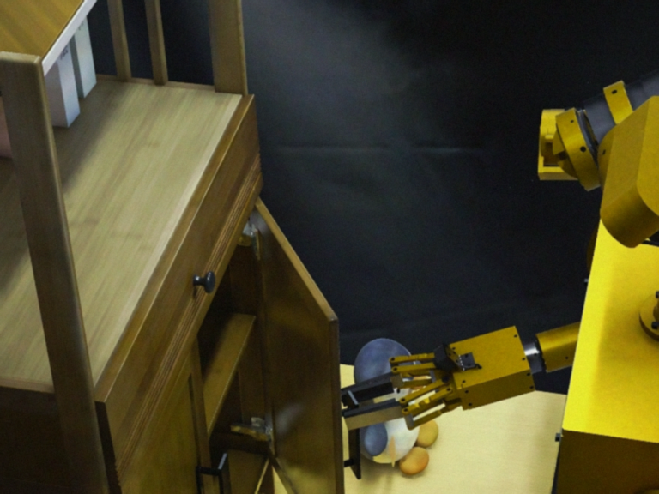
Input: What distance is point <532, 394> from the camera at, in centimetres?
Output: 261
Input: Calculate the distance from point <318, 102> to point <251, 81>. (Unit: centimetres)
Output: 12
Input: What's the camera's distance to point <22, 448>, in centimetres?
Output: 167
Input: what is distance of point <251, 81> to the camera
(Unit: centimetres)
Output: 275
